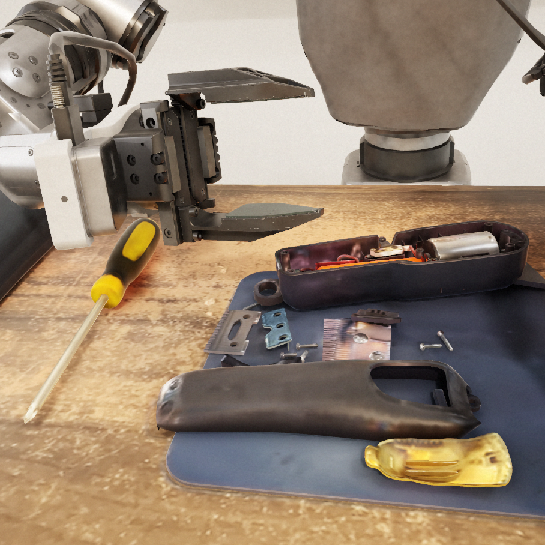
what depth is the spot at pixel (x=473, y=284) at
36.6 centimetres from the camera.
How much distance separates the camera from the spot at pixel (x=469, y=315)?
Around 36.1 centimetres.
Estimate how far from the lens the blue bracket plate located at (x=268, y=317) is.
Its depth is about 36.4 centimetres.
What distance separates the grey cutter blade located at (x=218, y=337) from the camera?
35.6 centimetres from the camera.
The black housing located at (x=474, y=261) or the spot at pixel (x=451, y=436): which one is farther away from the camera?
It would be the black housing located at (x=474, y=261).
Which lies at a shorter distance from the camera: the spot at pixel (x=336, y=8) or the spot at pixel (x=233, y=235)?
Going with the spot at pixel (x=233, y=235).
